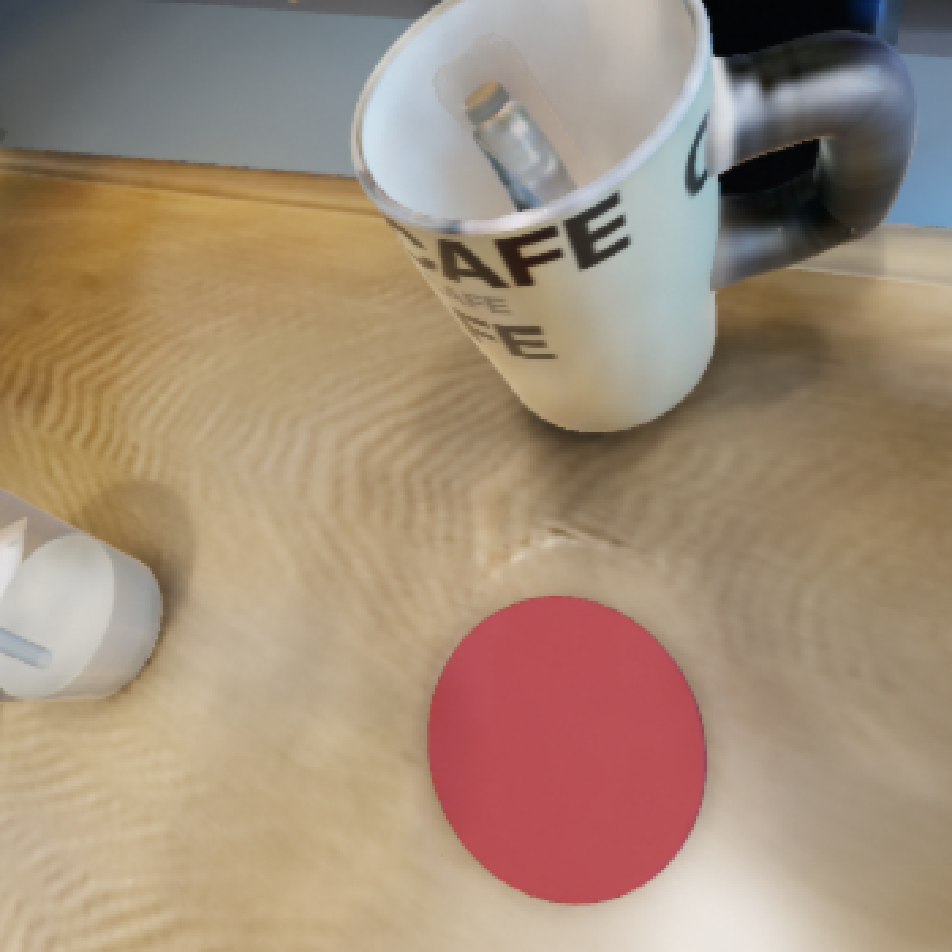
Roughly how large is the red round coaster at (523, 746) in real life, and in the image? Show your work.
True size ≈ 8.8 cm
Edges: (427, 750), (707, 750)
Apparent size = 707 - 427 = 280 px
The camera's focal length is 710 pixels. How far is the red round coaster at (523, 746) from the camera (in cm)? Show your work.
Distance from the camera = focal length × true size / apparent size = 710 × 8.8 / 280 = 22.3 cm
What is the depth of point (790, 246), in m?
0.20
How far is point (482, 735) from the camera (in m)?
0.23
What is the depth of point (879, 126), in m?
0.17
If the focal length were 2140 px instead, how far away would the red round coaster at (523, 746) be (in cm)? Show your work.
Distance from the camera = focal length × true size / apparent size = 2140 × 8.8 / 280 = 67.3 cm
